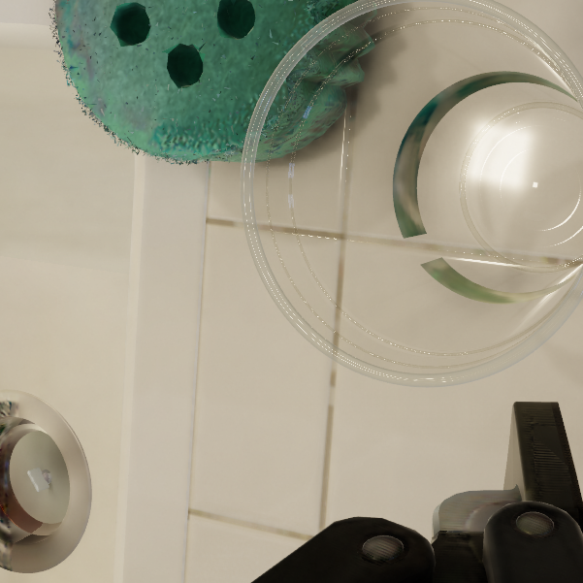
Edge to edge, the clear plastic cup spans 90mm.
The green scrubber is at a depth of 355mm.
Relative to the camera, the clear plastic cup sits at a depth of 325mm.
